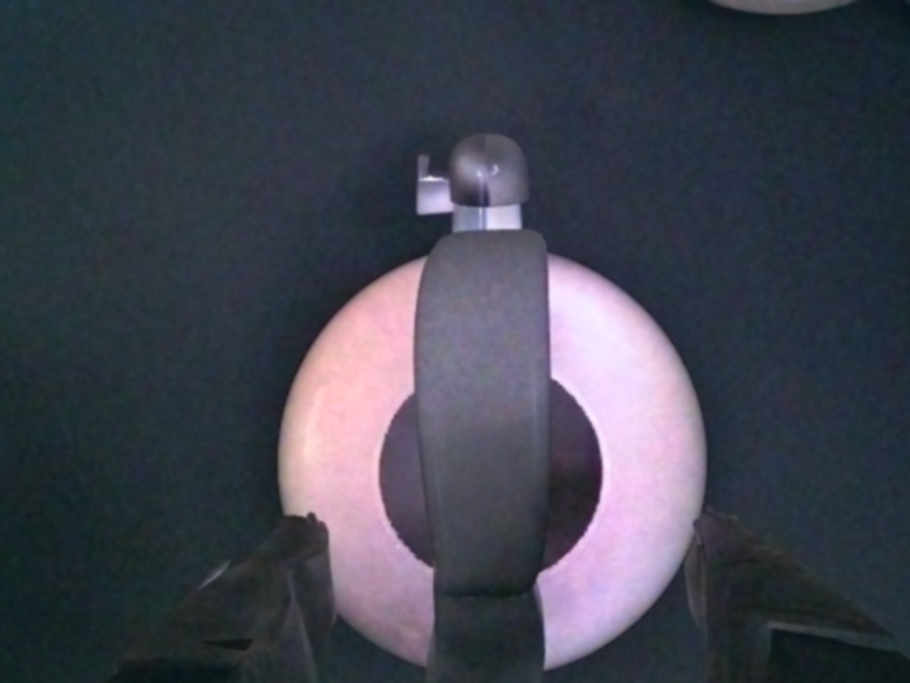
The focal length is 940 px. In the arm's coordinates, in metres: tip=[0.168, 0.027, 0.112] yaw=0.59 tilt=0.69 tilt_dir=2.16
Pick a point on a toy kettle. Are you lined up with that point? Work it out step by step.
Toy kettle: pixel (564, 426)
Where the gripper would land, going straight down: (509, 497)
Error right in the image ≈ 0.017 m
Error up in the image ≈ 0.008 m
Image right, in the arm's axes = (cos(yaw), sin(yaw)) = (cos(0.59), sin(0.59)) = (0.831, 0.556)
Image up, in the arm's axes = (-sin(yaw), cos(yaw)) = (-0.556, 0.831)
Move = error right * image right + error up * image up = 0.017 * (0.831, 0.556) + 0.008 * (-0.556, 0.831) = (0.010, 0.016) m
Target = tip + move = (0.168, 0.027) + (0.010, 0.016) = (0.178, 0.043) m
Length of the move = sqrt(0.010^2 + 0.016^2) = 0.019 m
Lined up (within 0.02 m)? 0.019 < 0.02, so yes
